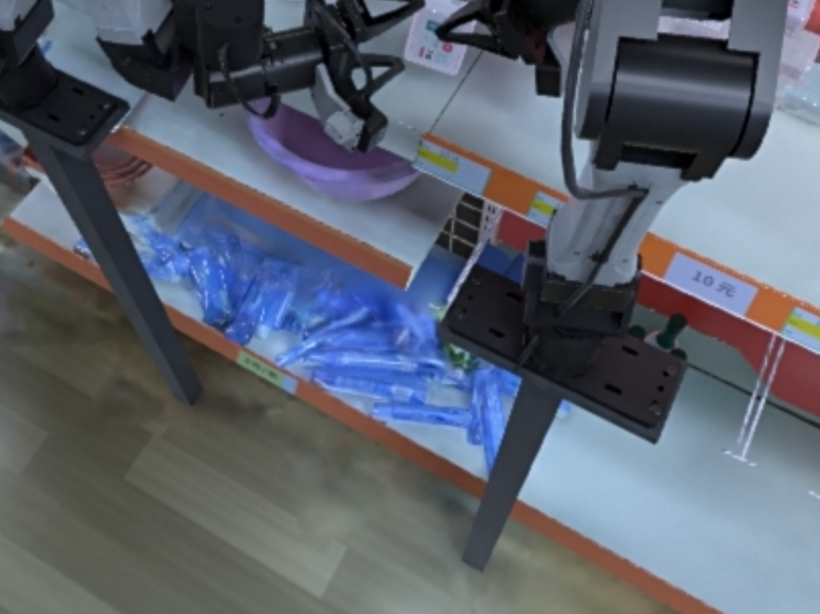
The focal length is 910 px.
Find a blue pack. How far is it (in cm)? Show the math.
Location: (373, 383)
Edges: (311, 376), (428, 394)
Span in the image = √((428 − 311)² + (394 − 376)²) = 118 px
True span ≈ 21.2 cm
Depth = focal length × true span / span in the image = 910 × 21.2 / 118 = 163.5 cm
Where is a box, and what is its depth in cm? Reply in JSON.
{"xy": [812, 106], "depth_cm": 92.9}
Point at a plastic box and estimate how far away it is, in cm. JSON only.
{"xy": [426, 23], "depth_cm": 85.5}
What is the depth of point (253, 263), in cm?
175.5
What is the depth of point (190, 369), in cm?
168.0
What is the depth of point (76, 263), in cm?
179.7
